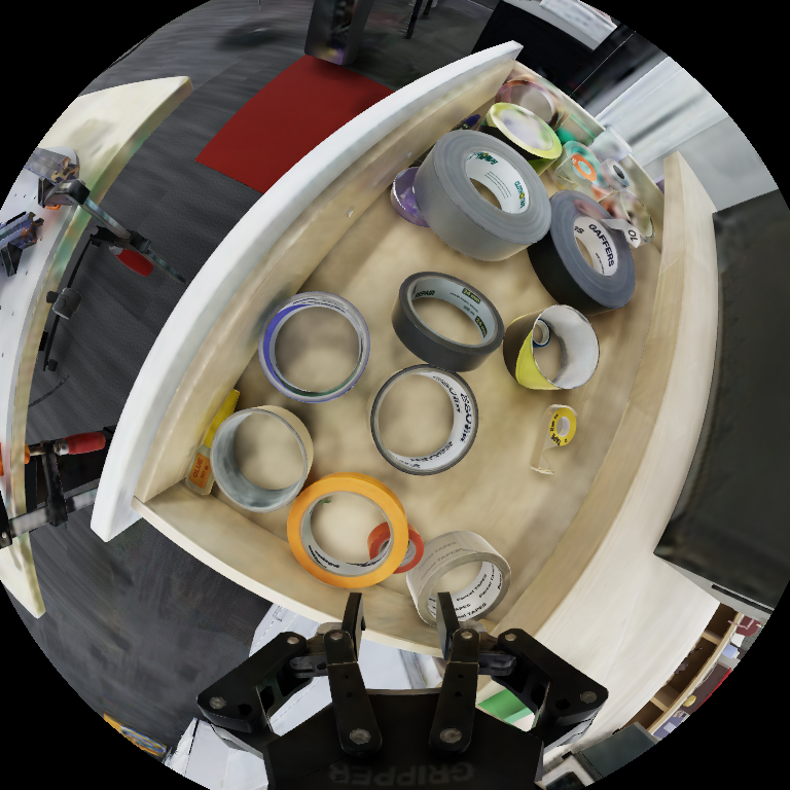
Which horizontal and vertical shift centers the end effector on the dark tape roll seen at (586,282)?
Answer:
20 cm to the right, 25 cm up
What's the tool-frame vertical offset between the gripper's line and the large grey tape roll seen at (471,229)?
Answer:
27 cm up
Where is the orange tape seen at (310,547) left-right relative to the gripper fingers, and how far?
Answer:
8 cm to the left
Give the distance from the end effector fingertips to the tape roll seen at (268,326).
Answer:
Around 21 cm
gripper to the black tape roll seen at (466,433): go left or go right?
Answer:
Right
Looking at the gripper, is the large grey tape roll seen at (471,229) off to its left or its right?
Answer:
Right
gap between jaw tips and pixel (392,427)?
Answer:
Around 16 cm
